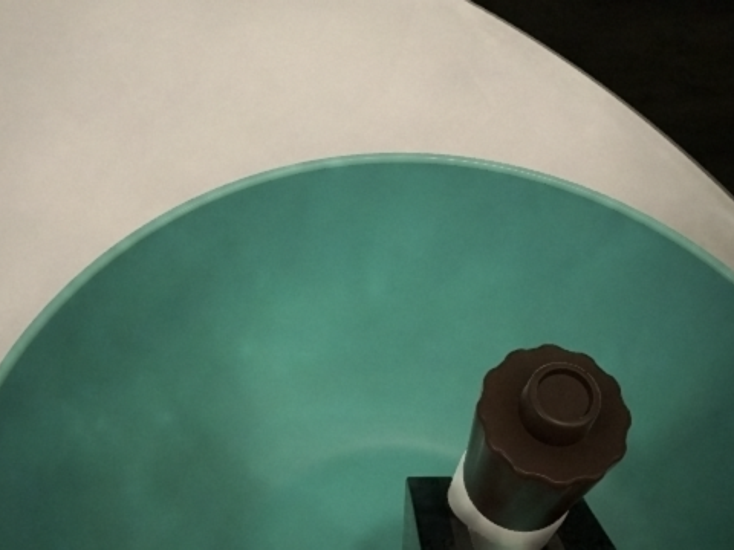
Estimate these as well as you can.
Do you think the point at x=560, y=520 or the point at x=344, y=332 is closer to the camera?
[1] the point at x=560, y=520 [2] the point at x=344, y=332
1
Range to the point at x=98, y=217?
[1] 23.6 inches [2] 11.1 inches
2
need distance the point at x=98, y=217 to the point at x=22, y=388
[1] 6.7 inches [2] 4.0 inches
2
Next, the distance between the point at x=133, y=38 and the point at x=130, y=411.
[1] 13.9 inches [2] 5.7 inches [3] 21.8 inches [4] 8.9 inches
2
